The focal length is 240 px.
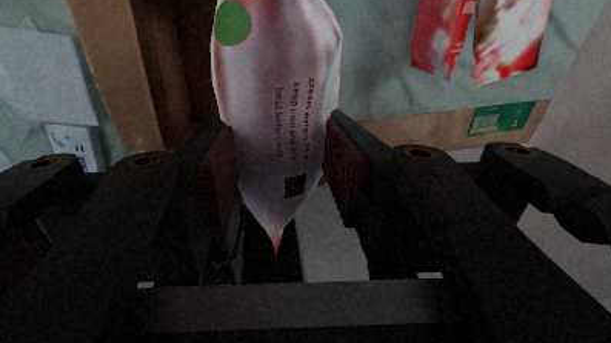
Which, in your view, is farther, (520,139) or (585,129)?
(585,129)

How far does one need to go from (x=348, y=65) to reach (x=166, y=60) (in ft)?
0.913

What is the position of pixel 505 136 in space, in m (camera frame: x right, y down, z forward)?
(0.404, -0.069, 0.556)

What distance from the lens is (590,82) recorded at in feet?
3.717

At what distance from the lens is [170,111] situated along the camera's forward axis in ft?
1.040

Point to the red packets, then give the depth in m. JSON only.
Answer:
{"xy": [454, 14], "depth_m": 0.329}

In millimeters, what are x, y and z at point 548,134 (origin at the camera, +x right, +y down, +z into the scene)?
(1081, -157, 1242)

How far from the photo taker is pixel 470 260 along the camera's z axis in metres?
0.025

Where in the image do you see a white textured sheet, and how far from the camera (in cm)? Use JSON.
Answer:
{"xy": [42, 54], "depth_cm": 31.7}

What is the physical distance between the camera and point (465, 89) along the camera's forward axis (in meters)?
0.485

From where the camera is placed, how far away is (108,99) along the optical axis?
0.263 m

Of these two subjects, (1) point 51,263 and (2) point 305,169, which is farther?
(2) point 305,169

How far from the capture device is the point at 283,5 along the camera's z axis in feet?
0.224

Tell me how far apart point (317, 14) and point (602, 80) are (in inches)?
63.32

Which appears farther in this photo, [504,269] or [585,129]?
[585,129]

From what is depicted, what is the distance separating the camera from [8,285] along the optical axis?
0.831m

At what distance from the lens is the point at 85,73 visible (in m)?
0.362

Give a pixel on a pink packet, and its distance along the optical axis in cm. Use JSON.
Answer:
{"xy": [282, 131], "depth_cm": 8.5}

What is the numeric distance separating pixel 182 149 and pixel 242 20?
4.0 cm

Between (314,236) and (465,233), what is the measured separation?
139.5 cm
